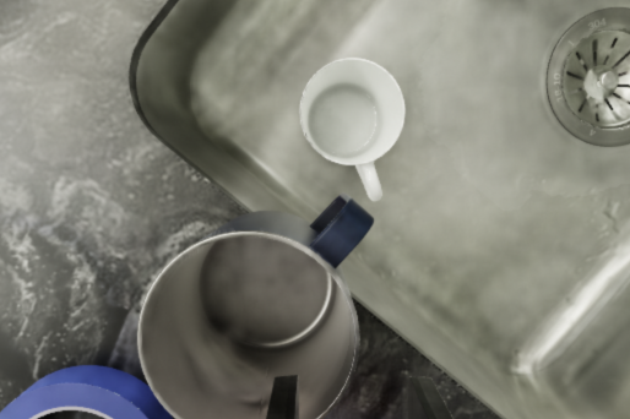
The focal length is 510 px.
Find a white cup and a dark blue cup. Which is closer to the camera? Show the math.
White cup: pixel (363, 97), depth ≈ 42.3 cm
Dark blue cup: pixel (215, 320), depth ≈ 29.4 cm
Depths: 29.4 < 42.3
Closer to the camera: dark blue cup
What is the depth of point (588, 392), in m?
0.391
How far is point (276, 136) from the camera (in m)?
0.437
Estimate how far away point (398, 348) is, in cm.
30.7
